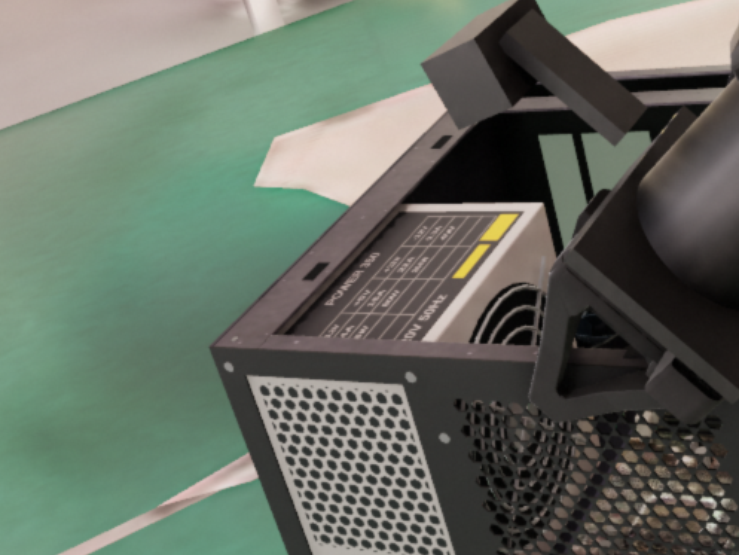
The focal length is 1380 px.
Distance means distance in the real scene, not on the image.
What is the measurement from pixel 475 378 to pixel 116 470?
1.356 ft

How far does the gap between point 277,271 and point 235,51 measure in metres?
0.62

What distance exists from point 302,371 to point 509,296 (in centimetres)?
10.1

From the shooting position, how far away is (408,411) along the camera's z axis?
535 mm

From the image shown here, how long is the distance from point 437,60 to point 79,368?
0.63 m

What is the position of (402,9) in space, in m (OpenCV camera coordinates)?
(0.038, -0.309, 1.596)

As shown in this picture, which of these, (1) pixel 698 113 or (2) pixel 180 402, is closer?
(1) pixel 698 113

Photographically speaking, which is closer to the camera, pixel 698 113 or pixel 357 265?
pixel 357 265

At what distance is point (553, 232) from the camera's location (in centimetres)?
79.2

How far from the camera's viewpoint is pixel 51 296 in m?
1.12

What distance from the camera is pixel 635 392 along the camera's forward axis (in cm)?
45.5

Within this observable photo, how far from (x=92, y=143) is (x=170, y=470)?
2.187 ft

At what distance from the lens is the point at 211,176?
4.175ft

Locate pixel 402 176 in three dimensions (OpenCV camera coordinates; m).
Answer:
(0.016, -0.049, 0.671)

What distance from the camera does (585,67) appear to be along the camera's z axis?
427 millimetres

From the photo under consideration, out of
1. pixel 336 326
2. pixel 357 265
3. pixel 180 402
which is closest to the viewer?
pixel 336 326

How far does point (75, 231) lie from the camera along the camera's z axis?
1.24 meters

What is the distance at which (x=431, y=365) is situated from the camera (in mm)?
514

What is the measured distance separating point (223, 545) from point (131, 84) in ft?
3.05

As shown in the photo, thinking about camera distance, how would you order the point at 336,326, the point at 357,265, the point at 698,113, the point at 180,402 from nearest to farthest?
the point at 336,326
the point at 357,265
the point at 698,113
the point at 180,402

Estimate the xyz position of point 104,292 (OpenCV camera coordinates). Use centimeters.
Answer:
(-20.7, 1.2, 110.5)

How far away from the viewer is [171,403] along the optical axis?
920 mm
